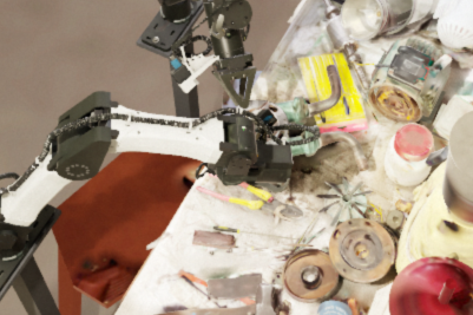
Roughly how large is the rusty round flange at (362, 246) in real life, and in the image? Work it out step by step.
Actual span ≈ 12.4 cm
Opposite edges: (362, 218), (362, 283)
Apparent span = 283 − 218 = 65 px
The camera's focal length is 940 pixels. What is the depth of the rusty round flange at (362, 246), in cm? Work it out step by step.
Depth = focal length × actual span / apparent span = 940 × 12.4 / 65 = 179.3 cm
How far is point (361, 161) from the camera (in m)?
1.840
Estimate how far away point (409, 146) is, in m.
1.793
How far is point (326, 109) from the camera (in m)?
1.901
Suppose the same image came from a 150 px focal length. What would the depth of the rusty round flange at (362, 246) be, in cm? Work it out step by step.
Depth = focal length × actual span / apparent span = 150 × 12.4 / 65 = 28.6 cm
